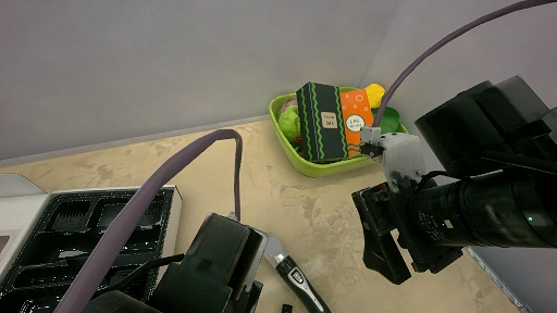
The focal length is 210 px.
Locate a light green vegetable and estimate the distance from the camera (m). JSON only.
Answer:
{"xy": [285, 125], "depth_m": 0.516}

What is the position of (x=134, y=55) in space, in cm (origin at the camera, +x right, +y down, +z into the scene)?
(-28.5, -19.9, 41.7)

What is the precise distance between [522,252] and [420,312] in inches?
10.32

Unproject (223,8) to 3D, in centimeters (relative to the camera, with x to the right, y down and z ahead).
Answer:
(-10.8, -29.2, 41.6)

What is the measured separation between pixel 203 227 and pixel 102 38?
1.400 ft

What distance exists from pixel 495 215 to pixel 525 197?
2.2 centimetres

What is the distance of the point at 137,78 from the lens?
451 mm

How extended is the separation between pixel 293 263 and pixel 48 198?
448 mm

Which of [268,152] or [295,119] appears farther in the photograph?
[268,152]

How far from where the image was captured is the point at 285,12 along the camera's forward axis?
18.38 inches

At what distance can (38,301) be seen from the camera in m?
0.315

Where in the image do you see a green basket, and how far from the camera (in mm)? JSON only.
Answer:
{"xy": [274, 111], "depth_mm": 619}

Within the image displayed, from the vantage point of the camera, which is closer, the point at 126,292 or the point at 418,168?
the point at 418,168

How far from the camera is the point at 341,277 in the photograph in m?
0.406

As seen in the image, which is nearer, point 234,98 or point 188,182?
point 188,182

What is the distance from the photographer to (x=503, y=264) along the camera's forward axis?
0.469 m

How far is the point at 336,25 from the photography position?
539mm

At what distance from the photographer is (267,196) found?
498mm

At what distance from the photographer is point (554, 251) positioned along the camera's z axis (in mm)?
392
